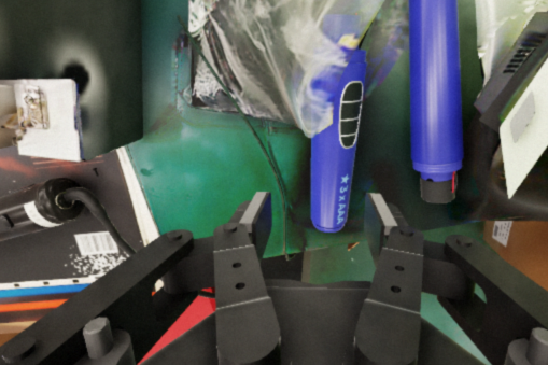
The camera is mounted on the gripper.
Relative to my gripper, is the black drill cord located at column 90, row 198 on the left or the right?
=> left
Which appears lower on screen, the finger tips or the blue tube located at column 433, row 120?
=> the finger tips
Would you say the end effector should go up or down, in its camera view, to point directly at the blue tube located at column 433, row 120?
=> up
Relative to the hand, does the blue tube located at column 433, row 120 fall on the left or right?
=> right
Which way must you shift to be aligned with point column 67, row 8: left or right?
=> left
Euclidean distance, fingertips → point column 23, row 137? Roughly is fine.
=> approx. 20 cm
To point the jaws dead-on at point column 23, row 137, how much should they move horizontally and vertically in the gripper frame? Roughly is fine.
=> left: 19 cm, up: 3 cm
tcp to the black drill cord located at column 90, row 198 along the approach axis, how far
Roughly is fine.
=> approx. 10 cm
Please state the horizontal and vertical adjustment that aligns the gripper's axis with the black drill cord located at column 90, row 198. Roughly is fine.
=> left: 20 cm, down: 4 cm
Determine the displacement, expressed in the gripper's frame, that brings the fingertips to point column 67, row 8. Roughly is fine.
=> left: 14 cm, up: 10 cm, forward: 4 cm
